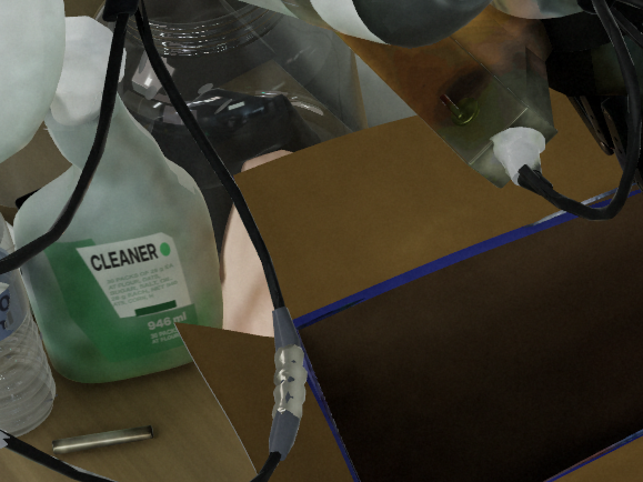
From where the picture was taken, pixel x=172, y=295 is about 1.64 metres away.
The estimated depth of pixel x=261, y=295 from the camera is 1.58 metres.
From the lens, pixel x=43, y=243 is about 0.95 metres away.
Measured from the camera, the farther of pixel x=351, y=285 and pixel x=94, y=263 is pixel x=94, y=263.
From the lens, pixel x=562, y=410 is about 1.50 metres away.
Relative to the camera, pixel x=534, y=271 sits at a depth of 1.42 metres.
